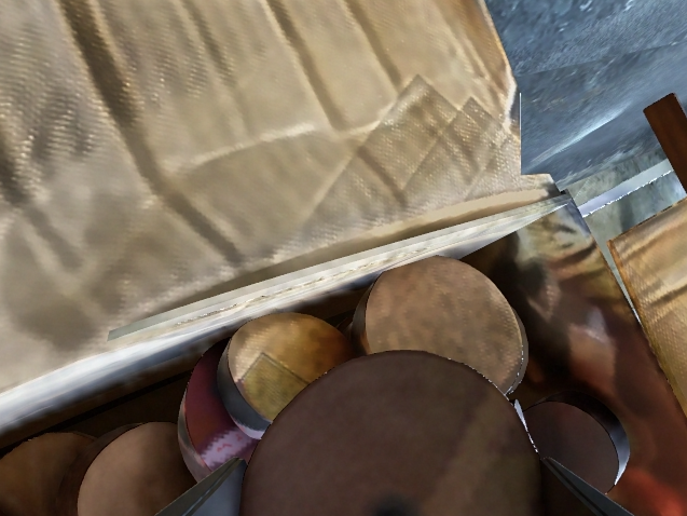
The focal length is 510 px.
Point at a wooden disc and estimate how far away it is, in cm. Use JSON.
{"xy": [381, 465], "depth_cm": 11.5}
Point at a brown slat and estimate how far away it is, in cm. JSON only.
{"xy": [676, 143], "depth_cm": 76.4}
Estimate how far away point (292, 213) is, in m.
0.173
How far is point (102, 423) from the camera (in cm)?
28.4
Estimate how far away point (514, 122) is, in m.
0.230
